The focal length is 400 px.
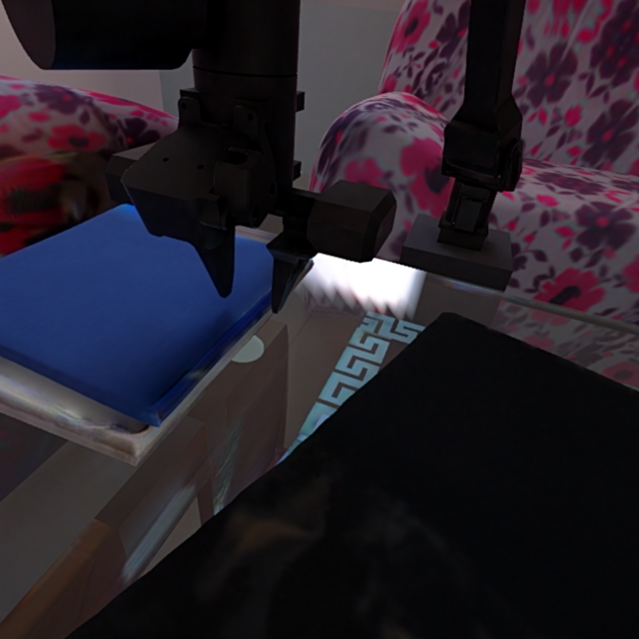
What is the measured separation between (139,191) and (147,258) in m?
0.202

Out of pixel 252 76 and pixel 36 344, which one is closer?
pixel 252 76

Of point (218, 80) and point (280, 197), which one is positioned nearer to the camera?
point (218, 80)

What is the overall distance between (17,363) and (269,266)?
8.18 inches

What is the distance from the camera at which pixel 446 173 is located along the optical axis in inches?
20.85

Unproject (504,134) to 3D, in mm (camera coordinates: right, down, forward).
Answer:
(202, -202, 440)

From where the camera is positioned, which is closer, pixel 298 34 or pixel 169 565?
pixel 169 565

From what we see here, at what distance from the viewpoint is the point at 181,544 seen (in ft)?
0.644

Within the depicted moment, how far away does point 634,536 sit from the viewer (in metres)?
0.222

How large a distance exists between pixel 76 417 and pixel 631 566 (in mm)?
313

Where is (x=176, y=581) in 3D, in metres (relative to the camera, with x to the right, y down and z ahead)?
(-0.065, 0.119, 0.183)

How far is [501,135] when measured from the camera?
1.441 feet

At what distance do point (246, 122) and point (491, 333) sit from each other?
279mm

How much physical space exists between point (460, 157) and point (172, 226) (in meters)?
0.396

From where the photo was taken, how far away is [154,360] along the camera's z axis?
0.871 feet

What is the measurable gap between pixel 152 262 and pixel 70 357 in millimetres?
133

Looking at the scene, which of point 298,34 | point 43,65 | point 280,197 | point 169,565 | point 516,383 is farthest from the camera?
point 516,383

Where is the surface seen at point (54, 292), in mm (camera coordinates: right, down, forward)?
(-208, -22, 317)

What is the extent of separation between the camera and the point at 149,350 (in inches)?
10.73

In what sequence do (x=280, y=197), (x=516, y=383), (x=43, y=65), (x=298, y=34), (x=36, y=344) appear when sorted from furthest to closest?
1. (x=516, y=383)
2. (x=36, y=344)
3. (x=280, y=197)
4. (x=298, y=34)
5. (x=43, y=65)

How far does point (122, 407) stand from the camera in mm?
237

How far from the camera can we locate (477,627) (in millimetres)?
180

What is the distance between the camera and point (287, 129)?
22.9 cm
